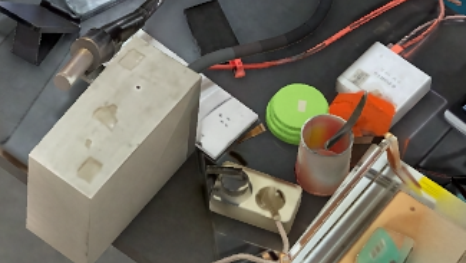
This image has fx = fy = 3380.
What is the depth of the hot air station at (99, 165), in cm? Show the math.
Actual size ~ 27.9 cm
Edges: (45, 242), (175, 60)
Size in pixels = sqrt((175 - 45)**2 + (242 - 60)**2) = 224 px
Distance from the camera = focal length * actual size / size in pixels = 3380 * 27.9 / 224 = 421.0 cm
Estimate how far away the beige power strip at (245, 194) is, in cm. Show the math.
Actual size ~ 10.8 cm
Edges: (215, 184), (296, 211)
Size in pixels = sqrt((296 - 215)**2 + (211 - 184)**2) = 85 px
Distance from the camera = focal length * actual size / size in pixels = 3380 * 10.8 / 85 = 429.5 cm
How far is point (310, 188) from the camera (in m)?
4.285
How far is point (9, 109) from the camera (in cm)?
437.8
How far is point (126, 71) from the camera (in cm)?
421.6
